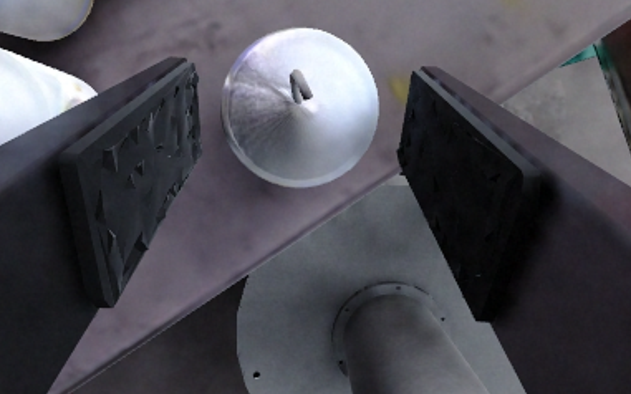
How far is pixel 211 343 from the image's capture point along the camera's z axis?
977mm

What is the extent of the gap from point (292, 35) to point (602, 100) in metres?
1.052

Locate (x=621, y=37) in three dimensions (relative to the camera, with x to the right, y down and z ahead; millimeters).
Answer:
(296, -157, 396)

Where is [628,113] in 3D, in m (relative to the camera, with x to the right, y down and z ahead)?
(0.327, -0.090, 0.433)

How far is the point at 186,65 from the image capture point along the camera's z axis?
0.082 meters

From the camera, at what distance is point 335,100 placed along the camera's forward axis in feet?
0.289

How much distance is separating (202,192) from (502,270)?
10.5 centimetres

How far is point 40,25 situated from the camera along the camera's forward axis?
108mm

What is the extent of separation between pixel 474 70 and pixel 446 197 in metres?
0.084

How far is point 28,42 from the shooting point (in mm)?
124

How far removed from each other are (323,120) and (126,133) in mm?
44

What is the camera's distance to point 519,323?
0.160ft

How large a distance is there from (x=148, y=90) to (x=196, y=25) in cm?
7.2

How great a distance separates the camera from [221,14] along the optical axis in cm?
12.5

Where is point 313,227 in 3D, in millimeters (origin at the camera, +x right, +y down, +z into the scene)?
(-1, 10, 142)

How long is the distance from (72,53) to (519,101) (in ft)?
3.134

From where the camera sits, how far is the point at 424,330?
0.553m

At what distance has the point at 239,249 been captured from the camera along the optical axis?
0.456 ft
